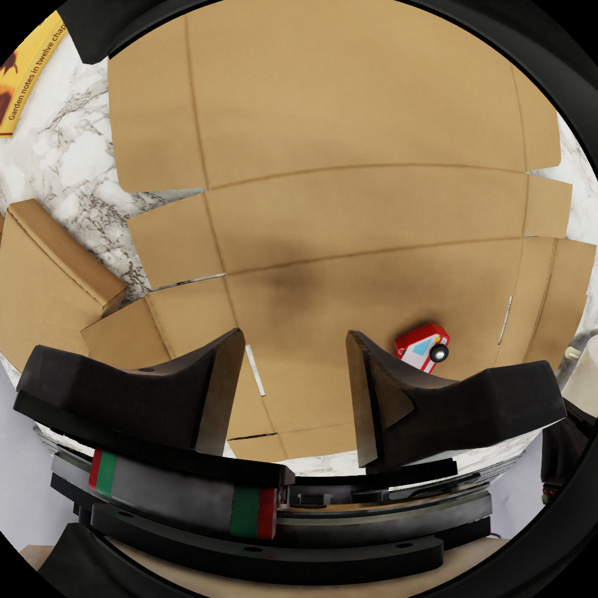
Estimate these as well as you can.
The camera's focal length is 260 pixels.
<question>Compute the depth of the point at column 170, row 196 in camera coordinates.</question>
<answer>About 15.0 cm.</answer>
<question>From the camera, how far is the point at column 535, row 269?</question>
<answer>The point at column 535, row 269 sits about 18.7 cm away.</answer>
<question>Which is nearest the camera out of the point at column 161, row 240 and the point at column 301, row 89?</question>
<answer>That's the point at column 301, row 89.</answer>
